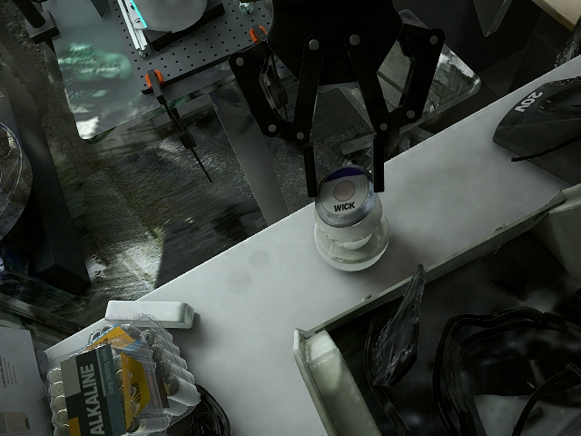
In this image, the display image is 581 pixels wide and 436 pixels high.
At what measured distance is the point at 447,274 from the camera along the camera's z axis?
0.321 meters

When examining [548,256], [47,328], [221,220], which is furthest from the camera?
[221,220]

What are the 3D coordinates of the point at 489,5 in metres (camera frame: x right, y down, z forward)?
(0.569, -0.605, 1.273)

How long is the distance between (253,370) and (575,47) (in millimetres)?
1125

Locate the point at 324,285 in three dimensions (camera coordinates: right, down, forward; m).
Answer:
(0.030, 0.059, 0.391)

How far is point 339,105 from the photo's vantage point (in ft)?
7.215

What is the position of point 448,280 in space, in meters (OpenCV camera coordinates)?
(0.113, 0.044, 0.318)

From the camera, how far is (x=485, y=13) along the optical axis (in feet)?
4.276

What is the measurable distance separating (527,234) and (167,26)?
832mm

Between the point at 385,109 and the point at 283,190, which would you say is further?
the point at 283,190

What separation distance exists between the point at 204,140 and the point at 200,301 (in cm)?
191.2

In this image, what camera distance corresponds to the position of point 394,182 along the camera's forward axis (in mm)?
425

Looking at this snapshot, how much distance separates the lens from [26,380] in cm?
33.0

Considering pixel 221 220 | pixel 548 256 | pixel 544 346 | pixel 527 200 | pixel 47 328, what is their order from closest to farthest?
1. pixel 544 346
2. pixel 548 256
3. pixel 527 200
4. pixel 47 328
5. pixel 221 220

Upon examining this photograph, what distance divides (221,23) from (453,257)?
2.719 ft

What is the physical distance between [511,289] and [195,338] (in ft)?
0.834

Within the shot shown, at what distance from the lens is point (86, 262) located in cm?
202.3

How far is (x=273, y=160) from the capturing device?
211.5 cm

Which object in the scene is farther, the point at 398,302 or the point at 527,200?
the point at 527,200

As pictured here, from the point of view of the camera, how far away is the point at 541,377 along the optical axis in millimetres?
282

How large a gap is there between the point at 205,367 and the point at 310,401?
0.300 ft

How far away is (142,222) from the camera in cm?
207.1
